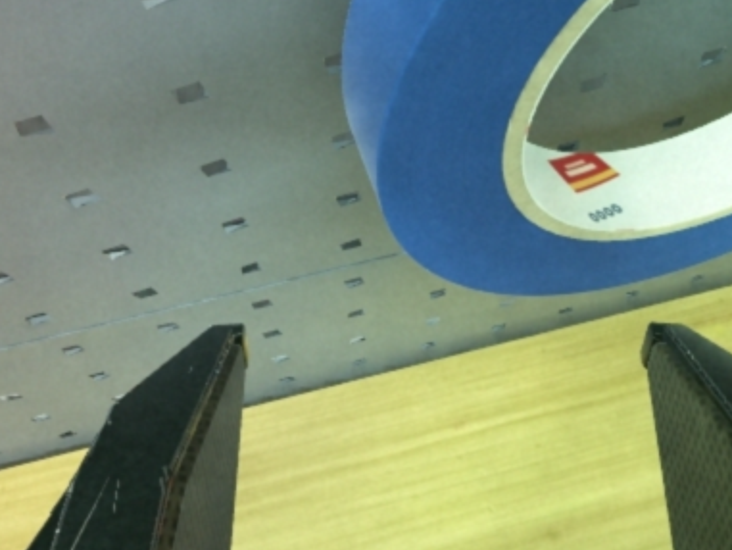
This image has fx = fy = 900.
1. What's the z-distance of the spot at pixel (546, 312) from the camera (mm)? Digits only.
301
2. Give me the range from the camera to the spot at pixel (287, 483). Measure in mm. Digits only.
294
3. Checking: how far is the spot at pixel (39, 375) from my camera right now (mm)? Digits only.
236
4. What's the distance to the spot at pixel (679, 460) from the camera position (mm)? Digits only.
88
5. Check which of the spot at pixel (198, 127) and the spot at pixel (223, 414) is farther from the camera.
spot at pixel (198, 127)
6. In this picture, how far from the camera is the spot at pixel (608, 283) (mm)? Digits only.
165
